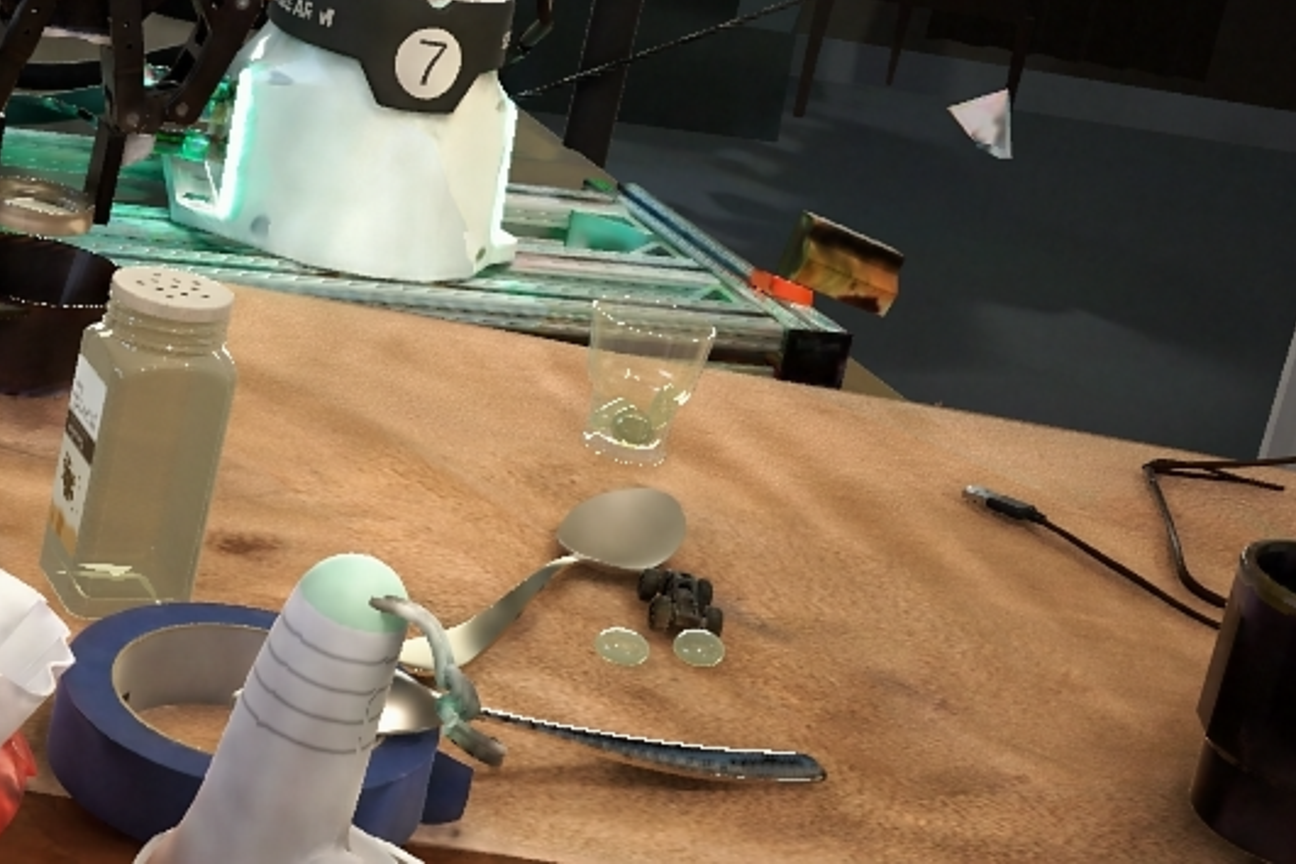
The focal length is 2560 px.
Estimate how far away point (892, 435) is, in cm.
116.2
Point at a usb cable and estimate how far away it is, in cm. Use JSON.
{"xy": [1187, 579], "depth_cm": 104.4}
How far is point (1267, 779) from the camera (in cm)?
79.8
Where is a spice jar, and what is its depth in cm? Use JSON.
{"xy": [157, 486], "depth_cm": 78.6}
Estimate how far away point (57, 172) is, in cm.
137.8
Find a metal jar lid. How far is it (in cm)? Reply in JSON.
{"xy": [15, 201], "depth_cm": 99.1}
